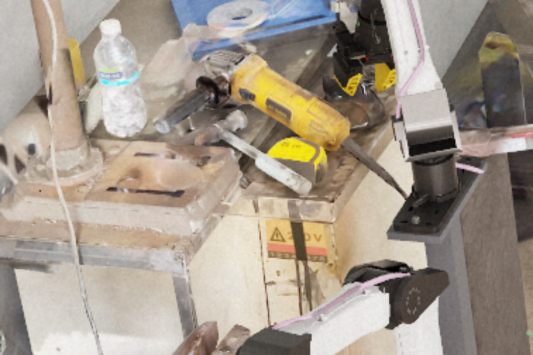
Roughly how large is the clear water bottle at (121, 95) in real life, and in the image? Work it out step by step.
Actual size ≈ 15.9 cm
Opposite edges: (110, 38), (129, 136)
Apparent size = √((129 - 110)² + (136 - 38)²) = 100 px
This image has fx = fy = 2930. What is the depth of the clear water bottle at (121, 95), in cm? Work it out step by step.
Depth = focal length · actual size / apparent size = 2930 · 15.9 / 100 = 465.9 cm
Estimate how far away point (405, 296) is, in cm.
379.7
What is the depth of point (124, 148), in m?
4.358
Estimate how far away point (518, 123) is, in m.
5.956
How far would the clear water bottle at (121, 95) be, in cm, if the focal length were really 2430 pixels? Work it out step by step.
Depth = focal length · actual size / apparent size = 2430 · 15.9 / 100 = 386.4 cm
